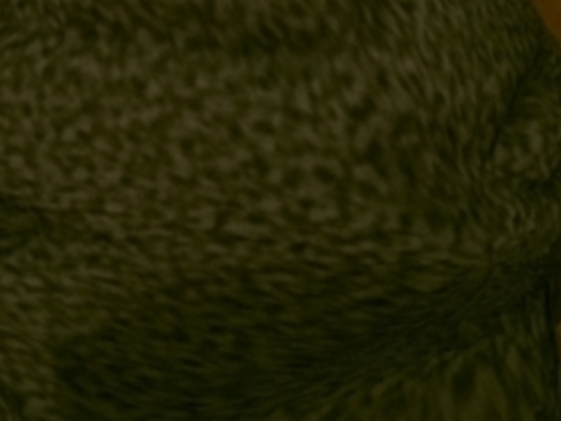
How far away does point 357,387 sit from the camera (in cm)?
15.4

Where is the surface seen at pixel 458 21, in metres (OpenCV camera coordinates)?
(0.026, -0.028, 0.148)

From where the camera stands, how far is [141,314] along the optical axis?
15.9 cm

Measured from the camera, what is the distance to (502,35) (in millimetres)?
152

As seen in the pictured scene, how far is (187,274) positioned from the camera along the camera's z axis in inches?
6.13

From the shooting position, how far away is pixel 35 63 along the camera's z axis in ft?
0.506

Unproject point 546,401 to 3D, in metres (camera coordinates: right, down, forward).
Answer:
(0.036, 0.025, 0.139)

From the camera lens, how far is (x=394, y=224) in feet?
0.500

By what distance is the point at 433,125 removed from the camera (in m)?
0.151

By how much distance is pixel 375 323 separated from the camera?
0.157 m

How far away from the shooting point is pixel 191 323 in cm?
15.8
